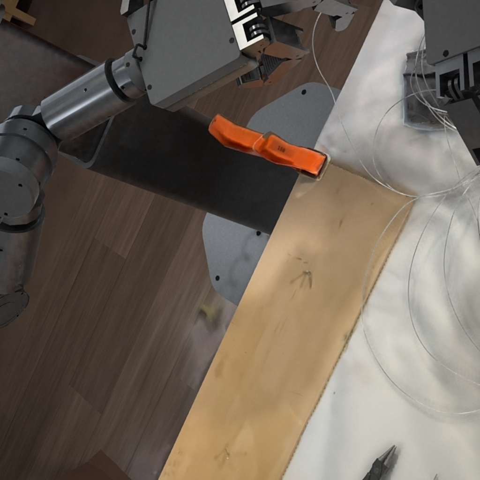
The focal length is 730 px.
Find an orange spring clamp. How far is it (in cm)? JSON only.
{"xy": [232, 132], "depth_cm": 87.9}
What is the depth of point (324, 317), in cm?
79.3
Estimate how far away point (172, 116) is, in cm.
105.7
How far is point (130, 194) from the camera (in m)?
2.470
